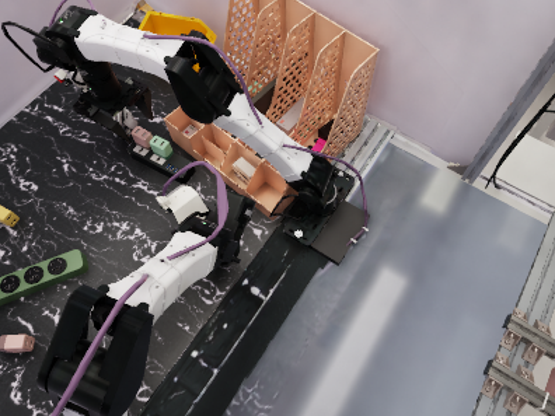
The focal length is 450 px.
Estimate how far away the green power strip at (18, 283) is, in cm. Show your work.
Actual span ~ 5.3 cm
Edges: (14, 271), (23, 296)
Span in the image = sqrt((23 - 14)**2 + (296 - 271)**2) = 27 px
Depth = focal length * actual span / span in the image = 450 * 5.3 / 27 = 88.3 cm
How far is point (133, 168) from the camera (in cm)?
104.2
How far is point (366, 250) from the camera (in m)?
0.97
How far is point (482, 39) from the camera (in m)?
0.79
